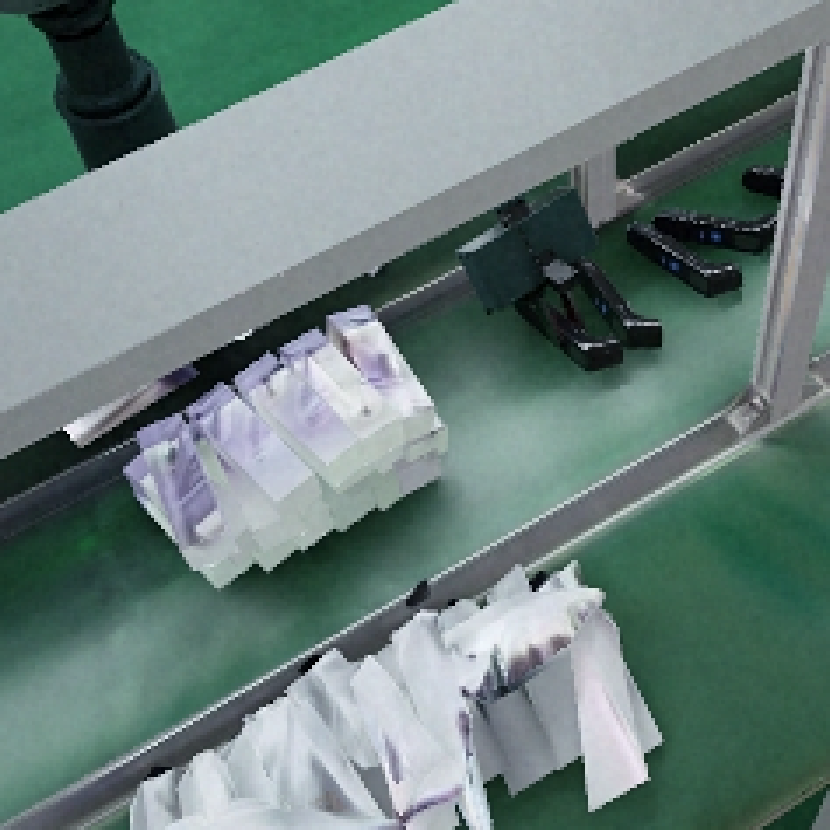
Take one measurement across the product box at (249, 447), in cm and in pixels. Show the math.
Real span ≈ 16.5 cm
Opposite edges: (201, 399), (307, 505)
Span in the image = √((307 − 201)² + (505 − 399)²) = 150 px
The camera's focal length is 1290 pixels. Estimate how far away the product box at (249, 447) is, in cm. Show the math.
Depth = focal length × real span ÷ span in the image = 1290 × 16.5 ÷ 150 = 141.9 cm
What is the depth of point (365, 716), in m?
1.188
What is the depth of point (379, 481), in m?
1.389
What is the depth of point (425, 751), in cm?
117.0
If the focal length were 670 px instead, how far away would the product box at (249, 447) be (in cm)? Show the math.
Depth = focal length × real span ÷ span in the image = 670 × 16.5 ÷ 150 = 73.7 cm
